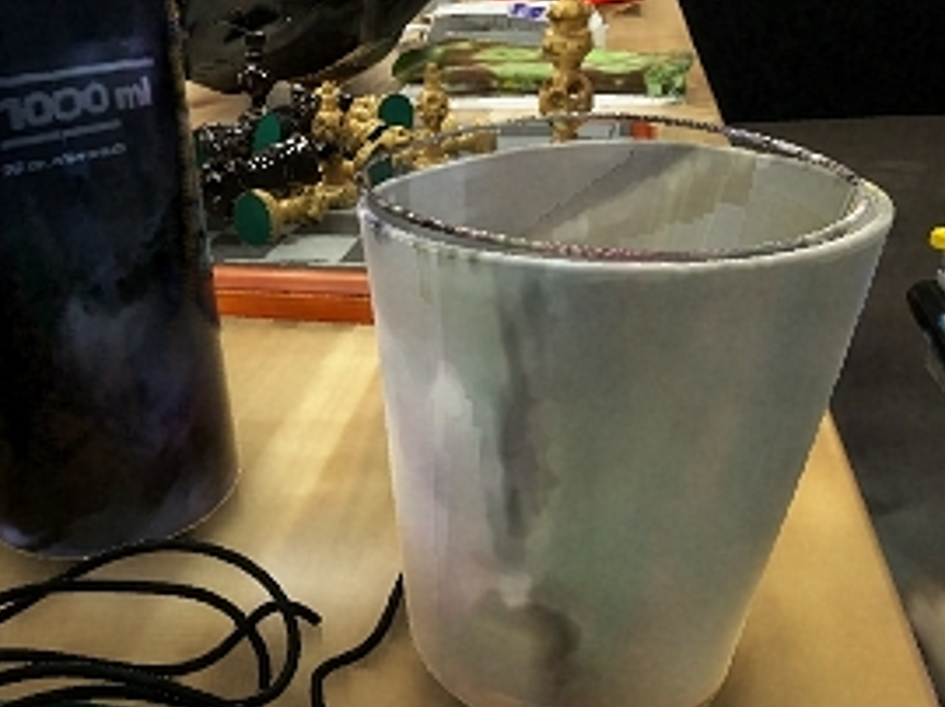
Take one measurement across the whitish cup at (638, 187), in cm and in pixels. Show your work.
True size ≈ 10.1 cm
Edge pixels: (357, 187), (867, 187)
Apparent size = 867 - 357 = 510 px
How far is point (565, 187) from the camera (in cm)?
23.4
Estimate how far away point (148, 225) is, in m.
0.248
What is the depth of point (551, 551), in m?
0.181
